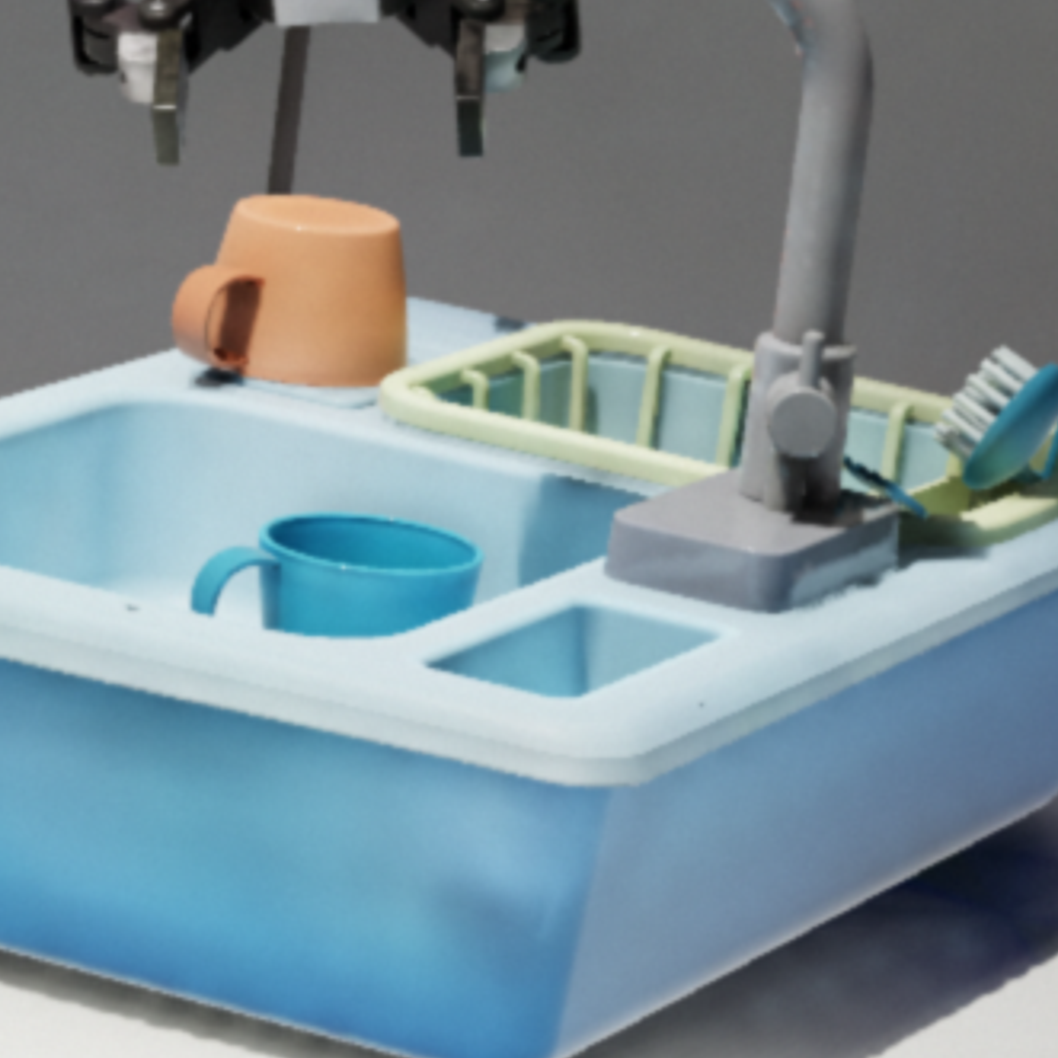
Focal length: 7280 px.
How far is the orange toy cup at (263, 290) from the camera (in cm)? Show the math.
Physical size ≈ 6.5 cm
Edge pixels: (179, 290), (405, 290)
Size in the image = 405 - 179 = 226 px
Distance from the camera = focal length · physical size / size in the image = 7280 · 6.5 / 226 = 209.4 cm
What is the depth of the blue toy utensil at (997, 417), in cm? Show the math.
Physical size ≈ 3.7 cm
Edge pixels: (977, 488), (1016, 355)
Size in the image = √((1016 - 977)² + (488 - 355)²) = 139 px
Distance from the camera = focal length · physical size / size in the image = 7280 · 3.7 / 139 = 193.8 cm
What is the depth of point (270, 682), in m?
1.699
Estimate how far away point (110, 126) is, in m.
2.722
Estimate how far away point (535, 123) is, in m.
2.687
